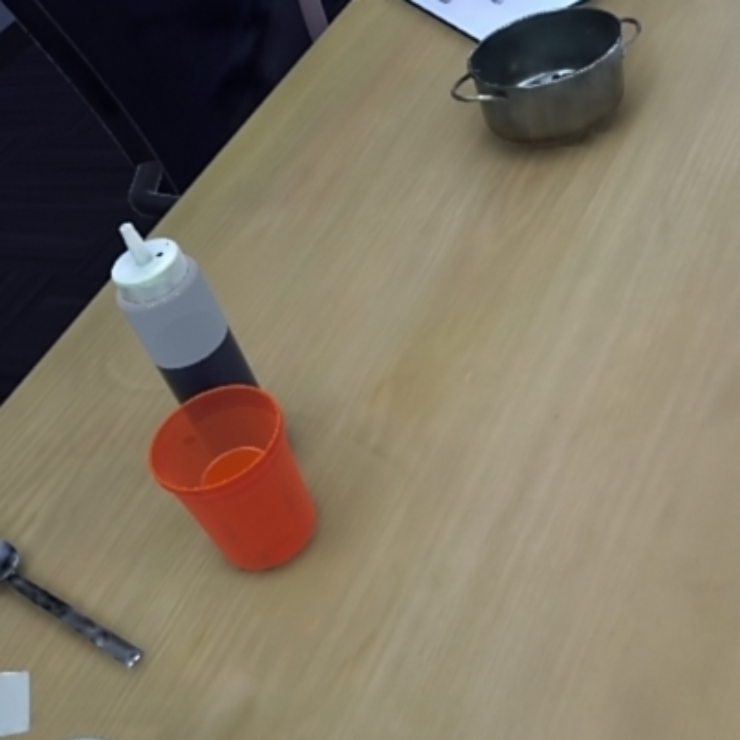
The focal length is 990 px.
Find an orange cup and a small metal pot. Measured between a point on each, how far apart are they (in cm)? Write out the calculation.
Orange cup: pixel (259, 535), depth ≈ 53.3 cm
Small metal pot: pixel (559, 119), depth ≈ 74.2 cm
Offset across the image ≈ 35.5 cm
Depth offset = 74.2 − 53.3 = 20.9 cm
Straight-line distance = √(offset across the image² + depth offset²) = √(35.5² + 20.9²) = 41.2 cm
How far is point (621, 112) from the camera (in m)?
0.770
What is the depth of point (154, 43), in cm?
114.8
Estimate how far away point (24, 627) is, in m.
0.583
